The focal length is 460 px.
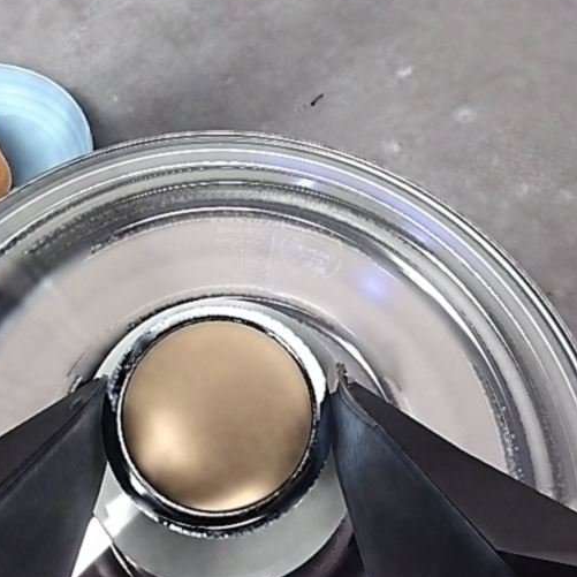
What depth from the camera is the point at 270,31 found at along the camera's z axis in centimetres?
42.8

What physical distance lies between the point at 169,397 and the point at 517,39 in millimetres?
490

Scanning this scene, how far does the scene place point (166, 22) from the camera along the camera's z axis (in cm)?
42.1

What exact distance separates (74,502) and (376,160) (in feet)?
1.150

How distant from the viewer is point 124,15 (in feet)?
1.379

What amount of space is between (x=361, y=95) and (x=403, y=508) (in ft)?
1.291

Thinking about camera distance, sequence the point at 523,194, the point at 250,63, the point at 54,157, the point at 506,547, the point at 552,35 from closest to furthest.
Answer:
the point at 506,547, the point at 54,157, the point at 523,194, the point at 250,63, the point at 552,35

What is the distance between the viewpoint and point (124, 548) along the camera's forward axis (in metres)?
0.095

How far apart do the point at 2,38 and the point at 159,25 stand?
0.463 ft

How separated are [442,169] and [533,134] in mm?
85

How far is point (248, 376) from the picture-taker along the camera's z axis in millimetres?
87

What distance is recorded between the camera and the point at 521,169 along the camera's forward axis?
389mm

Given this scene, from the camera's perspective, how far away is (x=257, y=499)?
80 millimetres

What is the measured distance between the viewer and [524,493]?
59mm

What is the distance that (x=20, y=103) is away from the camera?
1.173ft

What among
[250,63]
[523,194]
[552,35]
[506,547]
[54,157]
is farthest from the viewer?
[552,35]

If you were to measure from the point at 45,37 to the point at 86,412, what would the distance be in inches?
17.60

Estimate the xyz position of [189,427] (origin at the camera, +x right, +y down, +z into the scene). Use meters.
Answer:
(-0.018, 0.026, 0.081)

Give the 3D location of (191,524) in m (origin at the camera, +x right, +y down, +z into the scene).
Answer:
(-0.017, 0.041, 0.076)

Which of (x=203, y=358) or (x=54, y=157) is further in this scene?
(x=54, y=157)

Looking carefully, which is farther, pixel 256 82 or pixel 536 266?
pixel 256 82

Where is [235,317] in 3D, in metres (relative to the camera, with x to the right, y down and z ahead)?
(-0.011, 0.006, 0.093)

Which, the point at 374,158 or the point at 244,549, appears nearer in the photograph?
the point at 244,549
